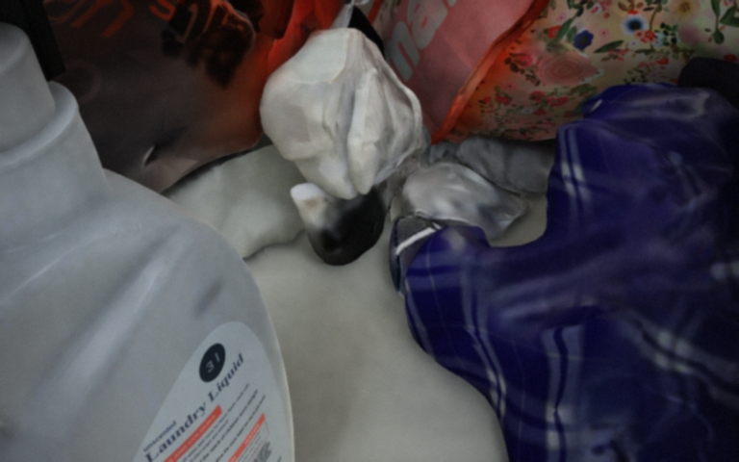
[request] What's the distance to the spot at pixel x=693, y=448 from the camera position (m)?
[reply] around 0.422 m
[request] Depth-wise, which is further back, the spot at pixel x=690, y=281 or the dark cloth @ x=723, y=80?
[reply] the dark cloth @ x=723, y=80
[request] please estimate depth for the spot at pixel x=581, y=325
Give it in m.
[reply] around 0.454 m
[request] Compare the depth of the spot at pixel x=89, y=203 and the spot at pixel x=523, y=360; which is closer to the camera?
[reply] the spot at pixel x=89, y=203
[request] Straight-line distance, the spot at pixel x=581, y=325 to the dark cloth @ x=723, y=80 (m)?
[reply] around 0.204 m
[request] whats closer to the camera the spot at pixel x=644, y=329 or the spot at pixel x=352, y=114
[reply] the spot at pixel x=644, y=329
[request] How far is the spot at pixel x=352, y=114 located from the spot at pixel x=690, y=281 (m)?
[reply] around 0.248 m
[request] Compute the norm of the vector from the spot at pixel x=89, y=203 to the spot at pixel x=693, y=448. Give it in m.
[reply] around 0.326 m
